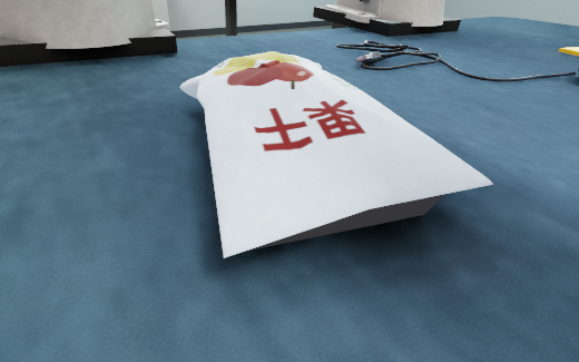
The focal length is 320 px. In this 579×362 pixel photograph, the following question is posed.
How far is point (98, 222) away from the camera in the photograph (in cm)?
13.1

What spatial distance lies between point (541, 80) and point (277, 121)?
353mm

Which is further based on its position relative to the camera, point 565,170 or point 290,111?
point 565,170

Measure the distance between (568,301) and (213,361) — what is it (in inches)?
4.81

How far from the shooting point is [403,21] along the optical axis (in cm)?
52.9

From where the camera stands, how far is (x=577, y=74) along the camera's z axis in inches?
15.51

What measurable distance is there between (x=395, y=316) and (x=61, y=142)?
19.6 cm

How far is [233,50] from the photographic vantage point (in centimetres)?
39.1

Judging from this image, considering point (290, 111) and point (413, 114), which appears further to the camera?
point (413, 114)

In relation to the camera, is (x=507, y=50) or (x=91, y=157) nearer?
(x=91, y=157)

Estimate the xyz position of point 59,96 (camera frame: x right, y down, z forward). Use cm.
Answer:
(-17.9, -6.5, 23.8)

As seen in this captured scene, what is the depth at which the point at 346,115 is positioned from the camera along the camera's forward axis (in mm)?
155

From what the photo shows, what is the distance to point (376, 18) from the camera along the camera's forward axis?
1.759ft

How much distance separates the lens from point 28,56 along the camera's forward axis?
28.8 centimetres

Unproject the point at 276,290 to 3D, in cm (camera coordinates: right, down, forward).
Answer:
(-0.5, 3.8, 11.2)

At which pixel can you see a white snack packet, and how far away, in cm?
(311, 164), 13.0 cm

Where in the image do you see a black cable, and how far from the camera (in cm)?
(362, 59), 34.8 cm

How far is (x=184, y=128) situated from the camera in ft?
0.683

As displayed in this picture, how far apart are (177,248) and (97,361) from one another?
0.044 meters
